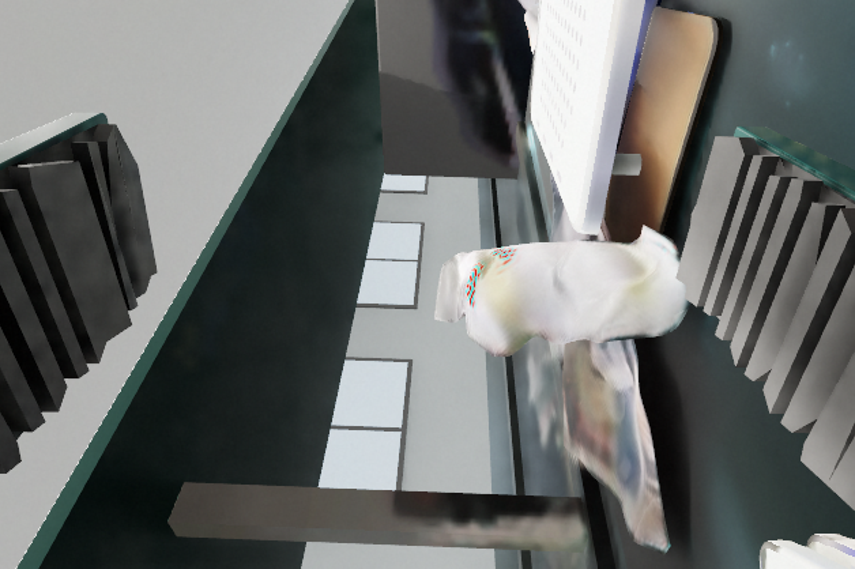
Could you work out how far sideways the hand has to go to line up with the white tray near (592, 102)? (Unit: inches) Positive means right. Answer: +1.7
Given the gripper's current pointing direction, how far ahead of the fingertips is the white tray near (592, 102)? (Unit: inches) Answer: 2.6
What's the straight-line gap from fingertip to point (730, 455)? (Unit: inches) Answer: 16.4
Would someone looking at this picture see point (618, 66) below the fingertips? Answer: no
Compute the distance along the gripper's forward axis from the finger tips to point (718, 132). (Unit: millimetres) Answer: 360
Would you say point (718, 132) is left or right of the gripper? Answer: right
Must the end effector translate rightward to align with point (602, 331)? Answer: yes
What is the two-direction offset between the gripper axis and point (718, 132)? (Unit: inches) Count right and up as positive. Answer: (+9.2, -3.8)
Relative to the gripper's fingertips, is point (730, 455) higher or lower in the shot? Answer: lower
